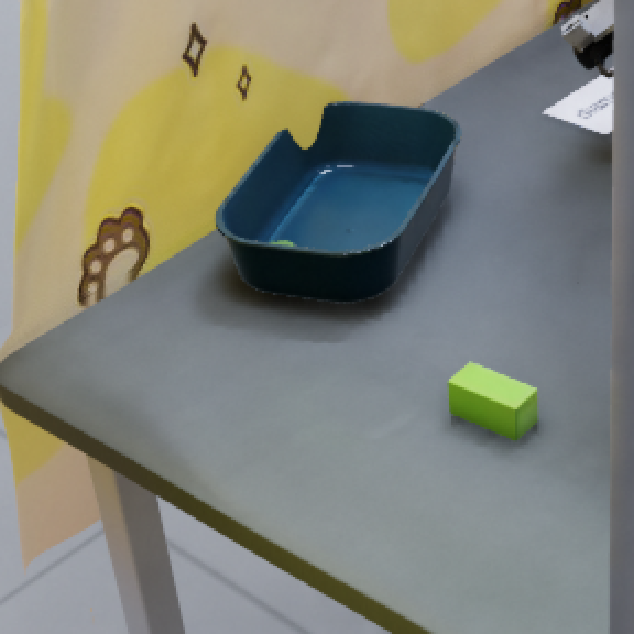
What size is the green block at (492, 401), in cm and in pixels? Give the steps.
True span ≈ 7.4 cm
Opposite edges: (446, 383), (538, 419)
Apparent span = √((538 − 446)² + (419 − 383)²) = 99 px
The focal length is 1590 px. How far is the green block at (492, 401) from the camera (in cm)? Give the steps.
Depth = focal length × true span / apparent span = 1590 × 7.4 / 99 = 118.8 cm
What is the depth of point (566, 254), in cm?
137.8
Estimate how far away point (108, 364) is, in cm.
129.9
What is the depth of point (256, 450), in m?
1.19
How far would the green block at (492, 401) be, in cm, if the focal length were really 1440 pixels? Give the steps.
Depth = focal length × true span / apparent span = 1440 × 7.4 / 99 = 107.6 cm
